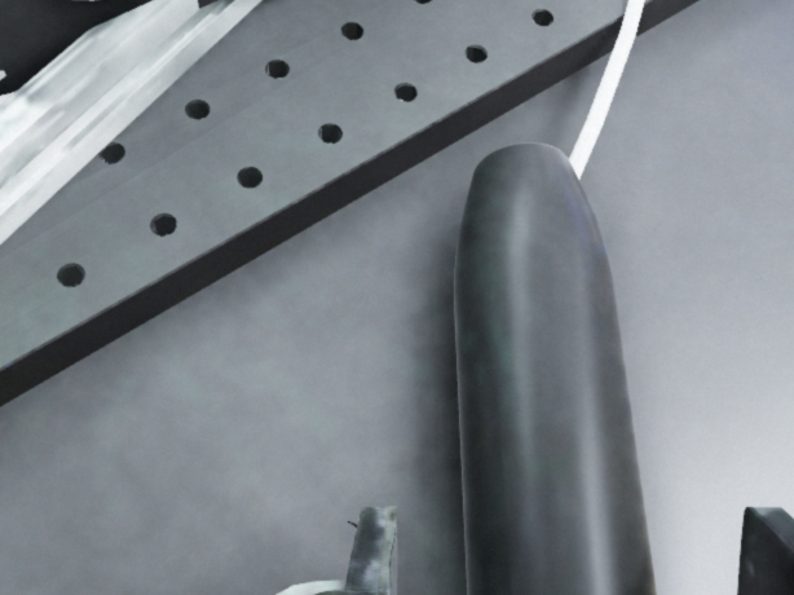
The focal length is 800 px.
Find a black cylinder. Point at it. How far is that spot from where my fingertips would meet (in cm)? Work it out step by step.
Where the fingertips would meet: at (558, 540), depth: about 16.5 cm
Black cylinder: at (542, 497), depth: about 16.0 cm
Forward = object depth - fingertip depth = 16.0 - 16.5 = -0.5 cm
Right of the fingertips: about -0.4 cm
Down from the fingertips: about -1.0 cm
Distance = sqrt(forward^2 + right^2 + down^2) = sqrt((-0.5)^2 + (-0.4)^2 + (-1.0)^2) = 1.2 cm
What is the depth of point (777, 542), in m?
0.14
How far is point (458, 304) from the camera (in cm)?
19.2
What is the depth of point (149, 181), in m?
0.20
